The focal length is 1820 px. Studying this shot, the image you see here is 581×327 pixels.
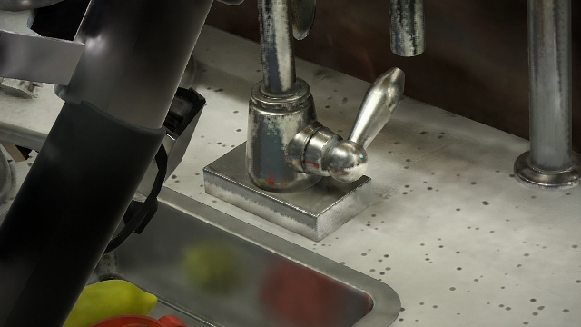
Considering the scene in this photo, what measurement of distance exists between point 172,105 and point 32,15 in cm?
9.4

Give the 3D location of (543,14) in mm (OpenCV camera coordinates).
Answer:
(142, -83, 1022)

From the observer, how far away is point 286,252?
1.033m

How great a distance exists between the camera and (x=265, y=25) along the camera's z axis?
1.017 meters

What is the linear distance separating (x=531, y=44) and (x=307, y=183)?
0.498 feet

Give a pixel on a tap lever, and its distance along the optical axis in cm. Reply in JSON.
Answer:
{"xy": [334, 159], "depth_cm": 102.8}

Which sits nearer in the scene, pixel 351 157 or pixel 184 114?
pixel 184 114

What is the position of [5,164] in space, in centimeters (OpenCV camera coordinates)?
(-17.5, 0.1, 112.0)

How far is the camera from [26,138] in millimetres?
770

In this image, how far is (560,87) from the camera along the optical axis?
3.441 feet

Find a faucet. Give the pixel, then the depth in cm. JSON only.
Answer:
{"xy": [277, 63], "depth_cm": 102.7}

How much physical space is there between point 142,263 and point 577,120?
28.0 centimetres

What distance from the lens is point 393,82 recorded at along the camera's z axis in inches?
41.12

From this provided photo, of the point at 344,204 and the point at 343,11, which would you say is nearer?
the point at 344,204

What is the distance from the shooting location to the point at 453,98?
3.787 ft

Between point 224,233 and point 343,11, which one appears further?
point 343,11

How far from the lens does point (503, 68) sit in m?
1.114

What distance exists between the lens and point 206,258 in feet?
3.535

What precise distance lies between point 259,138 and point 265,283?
84 millimetres
